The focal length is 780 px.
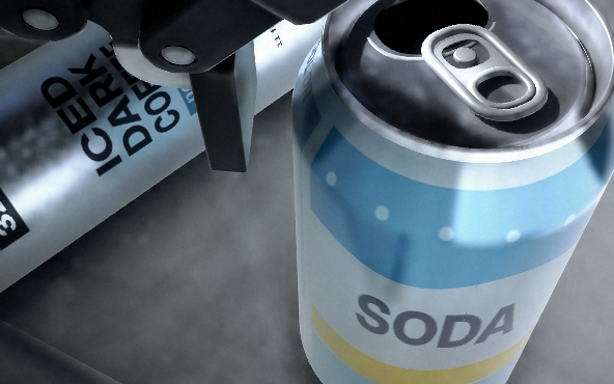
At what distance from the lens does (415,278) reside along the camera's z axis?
152mm

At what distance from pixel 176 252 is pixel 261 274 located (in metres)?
0.030

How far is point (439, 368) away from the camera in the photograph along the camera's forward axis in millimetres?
184

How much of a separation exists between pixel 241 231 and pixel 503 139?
14.4 cm

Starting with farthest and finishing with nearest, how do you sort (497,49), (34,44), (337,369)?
(34,44) > (337,369) > (497,49)

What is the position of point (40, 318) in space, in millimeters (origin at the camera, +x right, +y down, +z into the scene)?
(-84, 40, 247)

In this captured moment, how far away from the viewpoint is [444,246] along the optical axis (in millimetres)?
141

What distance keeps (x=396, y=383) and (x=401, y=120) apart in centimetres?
8.2

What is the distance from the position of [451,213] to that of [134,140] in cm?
12.6

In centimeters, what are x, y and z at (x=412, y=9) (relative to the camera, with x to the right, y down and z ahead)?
(2.2, -3.8, 16.4)

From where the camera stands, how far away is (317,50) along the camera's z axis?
15.5 cm

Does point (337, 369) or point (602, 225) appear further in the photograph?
point (602, 225)

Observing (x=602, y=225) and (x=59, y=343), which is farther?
(x=602, y=225)

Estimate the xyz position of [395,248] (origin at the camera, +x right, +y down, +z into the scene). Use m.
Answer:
(0.016, 0.011, 0.146)

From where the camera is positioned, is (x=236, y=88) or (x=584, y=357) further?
(x=584, y=357)

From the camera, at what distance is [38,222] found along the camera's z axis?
8.85 inches

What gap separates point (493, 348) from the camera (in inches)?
7.11

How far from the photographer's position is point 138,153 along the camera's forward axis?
238 millimetres

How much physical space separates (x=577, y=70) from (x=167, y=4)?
8.0 centimetres

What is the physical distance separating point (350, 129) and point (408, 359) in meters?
0.067

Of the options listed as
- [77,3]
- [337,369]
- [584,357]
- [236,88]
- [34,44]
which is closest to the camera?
[77,3]

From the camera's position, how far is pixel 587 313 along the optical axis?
0.811 ft

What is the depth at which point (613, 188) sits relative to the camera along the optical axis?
0.900 feet
